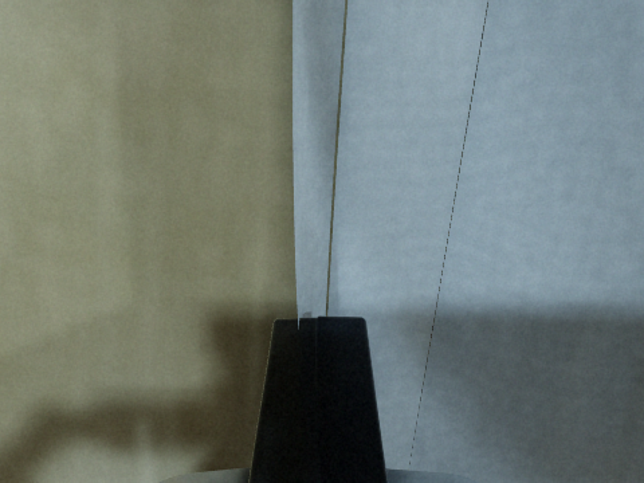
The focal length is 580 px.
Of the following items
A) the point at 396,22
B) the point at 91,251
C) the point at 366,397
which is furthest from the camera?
the point at 91,251

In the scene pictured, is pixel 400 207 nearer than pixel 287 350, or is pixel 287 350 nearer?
pixel 287 350

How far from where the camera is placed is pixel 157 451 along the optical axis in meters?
0.124

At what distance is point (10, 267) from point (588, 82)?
10.6 centimetres

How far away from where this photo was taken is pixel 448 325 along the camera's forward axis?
111 mm

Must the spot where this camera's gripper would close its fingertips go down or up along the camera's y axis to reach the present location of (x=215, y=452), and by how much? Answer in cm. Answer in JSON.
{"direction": "down", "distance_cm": 2.6}

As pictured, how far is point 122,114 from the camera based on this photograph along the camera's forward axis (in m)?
0.097

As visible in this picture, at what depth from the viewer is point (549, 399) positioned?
0.114 metres

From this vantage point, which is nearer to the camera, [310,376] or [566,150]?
[310,376]

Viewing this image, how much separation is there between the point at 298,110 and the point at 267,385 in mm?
33

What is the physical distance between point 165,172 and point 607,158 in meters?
0.075

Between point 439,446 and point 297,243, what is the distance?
0.231 ft

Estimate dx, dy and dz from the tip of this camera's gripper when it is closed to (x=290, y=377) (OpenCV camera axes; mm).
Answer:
(-3, -4, -18)

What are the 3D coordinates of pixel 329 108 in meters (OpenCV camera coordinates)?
(0.001, -0.019, 0.082)

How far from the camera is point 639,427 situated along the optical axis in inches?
4.31

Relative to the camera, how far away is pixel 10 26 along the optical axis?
9.2cm

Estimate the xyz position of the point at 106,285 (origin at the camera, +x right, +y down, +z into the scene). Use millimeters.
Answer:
(-41, 8, 109)

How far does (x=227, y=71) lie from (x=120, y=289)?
46 millimetres

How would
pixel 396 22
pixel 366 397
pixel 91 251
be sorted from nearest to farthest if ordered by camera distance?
pixel 366 397 < pixel 396 22 < pixel 91 251

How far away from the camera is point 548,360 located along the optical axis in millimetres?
111

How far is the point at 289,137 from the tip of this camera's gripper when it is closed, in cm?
4.1

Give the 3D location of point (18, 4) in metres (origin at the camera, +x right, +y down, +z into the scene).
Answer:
(-0.048, -0.037, 0.090)

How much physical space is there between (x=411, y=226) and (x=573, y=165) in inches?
1.13

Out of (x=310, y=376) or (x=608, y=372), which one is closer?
(x=310, y=376)

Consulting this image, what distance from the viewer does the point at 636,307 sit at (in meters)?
0.103

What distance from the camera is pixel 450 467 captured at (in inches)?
4.90

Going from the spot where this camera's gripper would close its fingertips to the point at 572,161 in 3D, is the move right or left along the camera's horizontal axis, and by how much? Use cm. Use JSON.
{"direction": "right", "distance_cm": 4.3}
